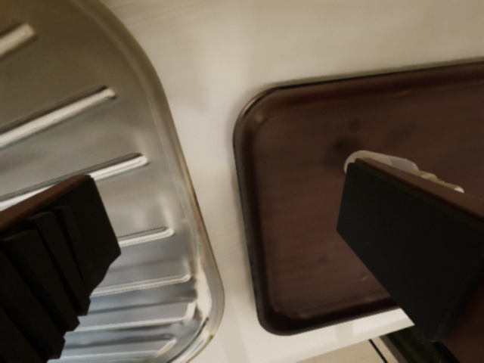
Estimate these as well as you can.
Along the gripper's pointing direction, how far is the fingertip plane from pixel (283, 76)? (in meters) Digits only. 0.157
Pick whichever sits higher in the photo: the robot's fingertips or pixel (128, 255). the robot's fingertips
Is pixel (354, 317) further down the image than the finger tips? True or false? true
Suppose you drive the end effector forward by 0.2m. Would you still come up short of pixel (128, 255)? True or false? false
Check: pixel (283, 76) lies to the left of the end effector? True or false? false
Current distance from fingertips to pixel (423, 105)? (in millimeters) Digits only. 269
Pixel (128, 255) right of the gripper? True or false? false
